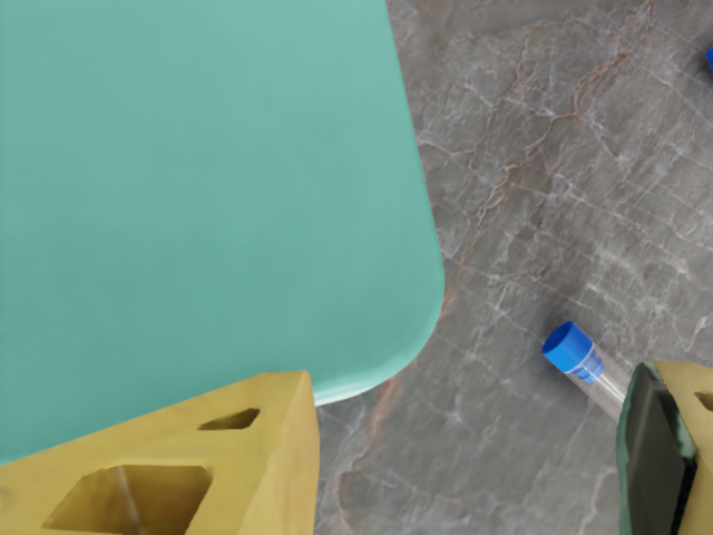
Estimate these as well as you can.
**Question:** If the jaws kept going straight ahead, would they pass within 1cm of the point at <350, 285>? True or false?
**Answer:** False

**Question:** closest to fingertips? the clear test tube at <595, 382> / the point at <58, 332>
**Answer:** point at <58, 332>

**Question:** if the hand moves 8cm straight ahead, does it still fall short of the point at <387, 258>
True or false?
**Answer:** False

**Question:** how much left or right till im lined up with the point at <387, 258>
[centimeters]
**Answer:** 1 to the left

